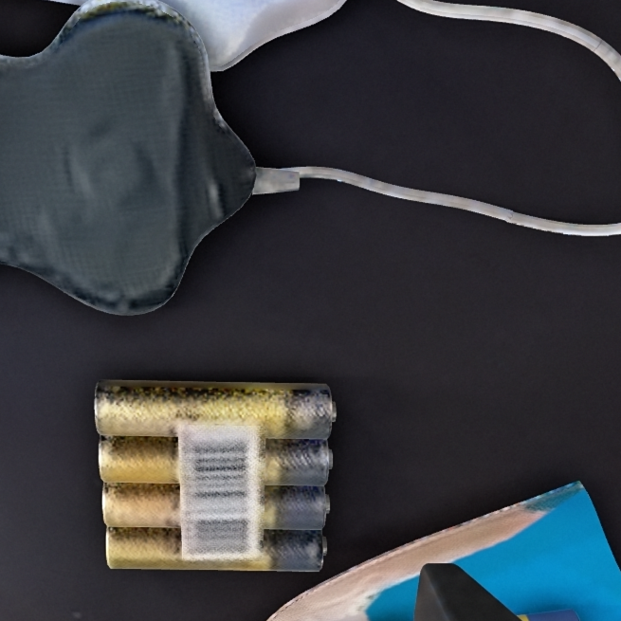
- how far sideways is pixel 601,45 from the tool tip
Measure in centimetres.
- 5.4 cm to the right
- How would the gripper need to translate, in its own coordinates, for its tips to touch the electrode accessory at 276,181, in centimetres?
- 1.3 cm to the right; 3.7 cm up; 5.8 cm forward
- Measure the sideways offset of pixel 509,440 from the jaws. Measure in centimetres.
- 6.1 cm to the right
- Give the distance from the end effector fingertips to pixel 364,27. Measure in centimetres.
- around 9.1 cm
- How far is it, along the gripper's heading, from the fingertips to pixel 601,45, in centimetres?
- around 4.0 cm
